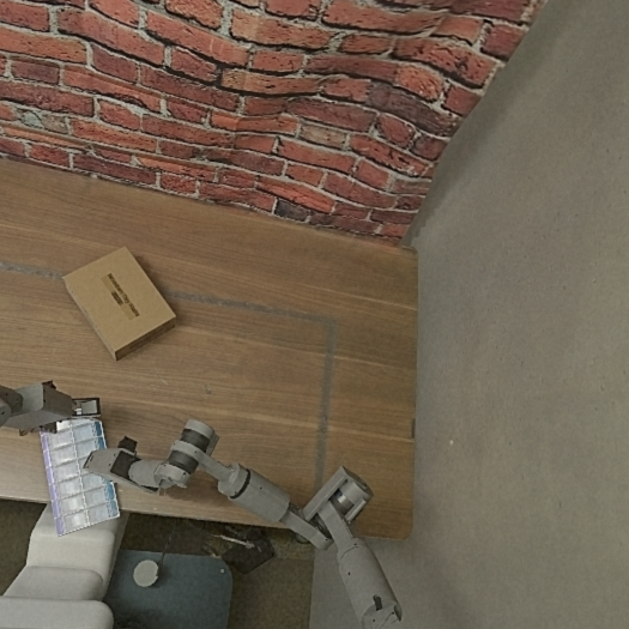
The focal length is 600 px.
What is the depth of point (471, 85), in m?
1.152
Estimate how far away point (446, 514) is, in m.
1.207
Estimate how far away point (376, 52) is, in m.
1.113
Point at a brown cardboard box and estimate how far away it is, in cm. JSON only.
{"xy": [131, 296], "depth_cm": 129.4}
